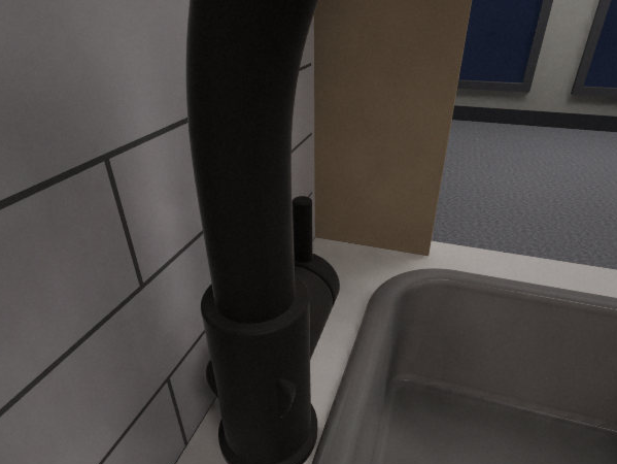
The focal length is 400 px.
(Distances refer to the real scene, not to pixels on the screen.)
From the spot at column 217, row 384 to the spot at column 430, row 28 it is 0.182m.
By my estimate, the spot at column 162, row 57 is 0.104m from the camera.
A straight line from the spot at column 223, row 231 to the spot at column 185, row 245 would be 0.038m long.
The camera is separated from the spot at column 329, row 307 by 0.153m.
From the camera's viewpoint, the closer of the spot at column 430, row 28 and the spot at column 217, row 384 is the spot at column 217, row 384.
